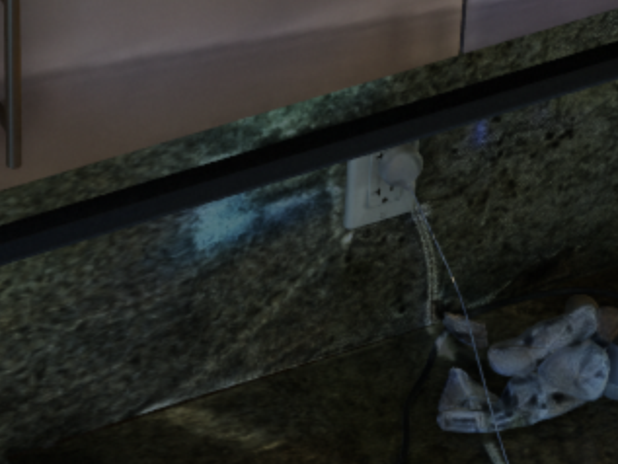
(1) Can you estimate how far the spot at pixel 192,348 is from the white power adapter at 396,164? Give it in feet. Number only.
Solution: 0.8
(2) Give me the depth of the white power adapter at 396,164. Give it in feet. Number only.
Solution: 13.6
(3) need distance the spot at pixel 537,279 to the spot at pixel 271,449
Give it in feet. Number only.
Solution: 1.1
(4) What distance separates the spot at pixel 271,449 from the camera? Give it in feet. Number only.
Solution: 13.8
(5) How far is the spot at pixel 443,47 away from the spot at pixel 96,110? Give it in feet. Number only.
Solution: 1.0
